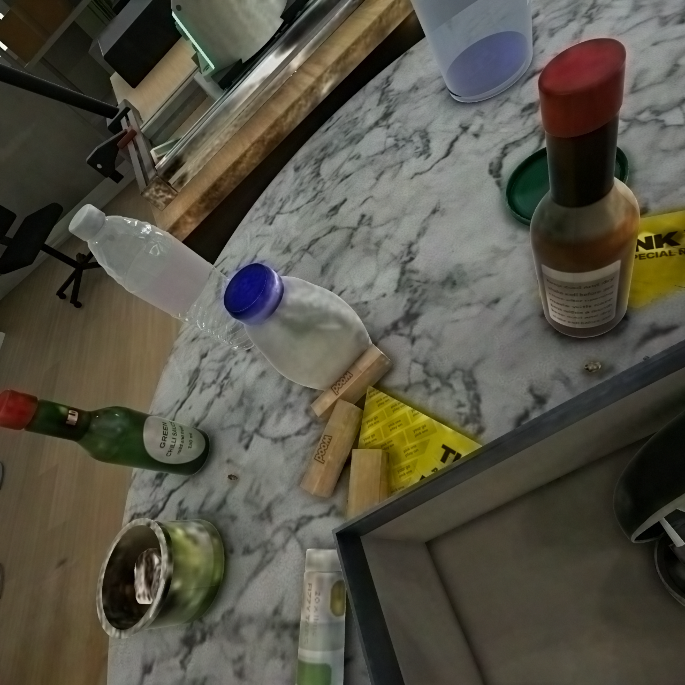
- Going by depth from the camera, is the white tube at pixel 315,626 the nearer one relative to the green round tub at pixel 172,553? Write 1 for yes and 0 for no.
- 1
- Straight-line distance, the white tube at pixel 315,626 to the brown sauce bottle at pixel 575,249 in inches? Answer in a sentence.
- The distance is about 11 in.
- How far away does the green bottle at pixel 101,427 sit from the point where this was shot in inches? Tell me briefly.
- Approximately 12 in.
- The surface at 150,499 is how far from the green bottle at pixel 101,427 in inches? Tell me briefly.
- About 5 in.
